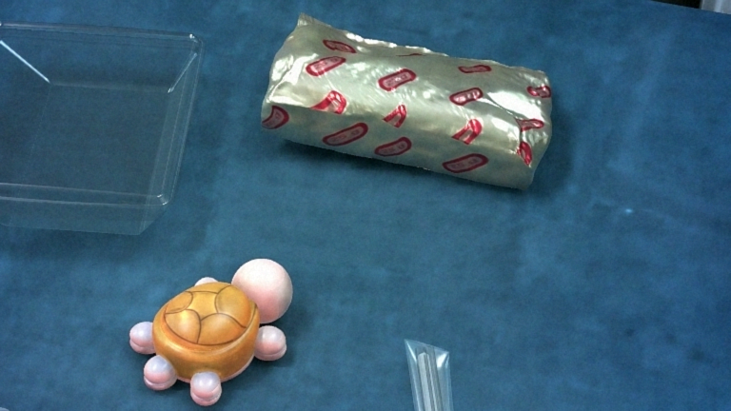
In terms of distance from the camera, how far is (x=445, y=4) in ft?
3.46

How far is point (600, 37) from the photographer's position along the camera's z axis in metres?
1.04

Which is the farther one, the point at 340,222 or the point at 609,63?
the point at 609,63

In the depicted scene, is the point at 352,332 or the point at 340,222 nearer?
the point at 352,332

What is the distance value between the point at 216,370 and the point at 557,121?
0.27 meters

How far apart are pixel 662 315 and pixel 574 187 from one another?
3.86 inches

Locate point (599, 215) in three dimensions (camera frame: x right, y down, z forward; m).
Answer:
(0.120, 0.005, 0.924)

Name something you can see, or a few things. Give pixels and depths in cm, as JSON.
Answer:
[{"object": "gold wrapped package", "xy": [312, 87], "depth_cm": 92.5}, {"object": "clear wrapped straw", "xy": [435, 386], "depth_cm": 81.7}]

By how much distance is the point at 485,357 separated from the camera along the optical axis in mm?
847

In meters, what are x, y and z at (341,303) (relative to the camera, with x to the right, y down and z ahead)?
(-0.012, 0.047, 0.870)

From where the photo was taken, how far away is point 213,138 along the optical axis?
37.69 inches

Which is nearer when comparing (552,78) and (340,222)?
(340,222)

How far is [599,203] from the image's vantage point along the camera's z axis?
0.93m

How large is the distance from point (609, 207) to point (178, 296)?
9.38 inches

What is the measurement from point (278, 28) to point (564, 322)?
27.2 cm

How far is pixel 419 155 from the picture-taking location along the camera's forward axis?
931 mm

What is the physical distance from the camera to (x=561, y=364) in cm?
84.6

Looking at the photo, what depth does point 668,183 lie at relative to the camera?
3.100ft
